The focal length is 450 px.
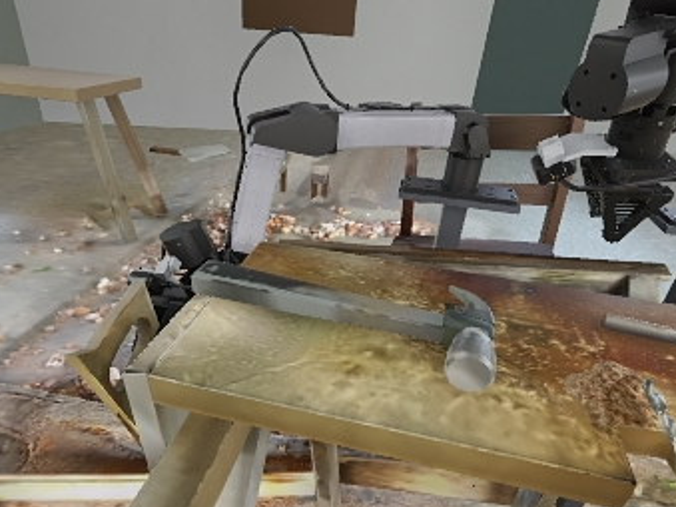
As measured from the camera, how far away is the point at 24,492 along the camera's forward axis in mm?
1099

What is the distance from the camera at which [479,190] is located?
0.836 metres

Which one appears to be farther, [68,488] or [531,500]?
[68,488]

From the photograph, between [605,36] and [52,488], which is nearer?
[605,36]

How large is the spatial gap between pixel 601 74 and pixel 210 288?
43.0cm

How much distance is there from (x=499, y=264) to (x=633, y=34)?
0.291 meters

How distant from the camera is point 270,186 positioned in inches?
28.06

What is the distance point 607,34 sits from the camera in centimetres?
42.4

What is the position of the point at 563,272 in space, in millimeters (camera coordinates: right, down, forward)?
(295, 28, 611)

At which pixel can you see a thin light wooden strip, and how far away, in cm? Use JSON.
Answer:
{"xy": [48, 490], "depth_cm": 110.0}

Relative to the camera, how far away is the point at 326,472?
0.893 metres

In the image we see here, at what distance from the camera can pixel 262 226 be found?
0.738m

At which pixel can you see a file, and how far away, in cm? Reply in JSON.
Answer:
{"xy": [669, 332], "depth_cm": 49.3}

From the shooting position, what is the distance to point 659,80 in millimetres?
435

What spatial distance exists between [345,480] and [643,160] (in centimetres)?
90.5

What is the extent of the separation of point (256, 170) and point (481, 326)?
414mm

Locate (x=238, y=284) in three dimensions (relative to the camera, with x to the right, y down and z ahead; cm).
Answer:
(-10.9, 3.5, 48.4)

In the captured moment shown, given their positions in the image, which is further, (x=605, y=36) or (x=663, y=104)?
(x=663, y=104)

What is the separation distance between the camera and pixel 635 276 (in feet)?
1.955
